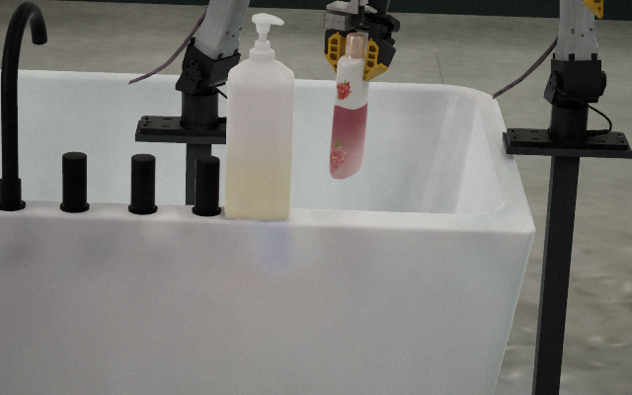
sensor-to-black tap knob near 146,197 distance - 3.10 m
the white soap pump bottle near 262,79 depth from viewpoint - 3.02 m
the white soap pump bottle near 262,79 to the black gooseneck tub spout near 8,104 dist - 0.38 m
estimated depth of the spot at pixel 565,128 - 3.42 m
the black gooseneck tub spout near 8,104 depth (from camera) - 3.05 m
viewer distance to the spot at pixel 553,170 - 3.45 m
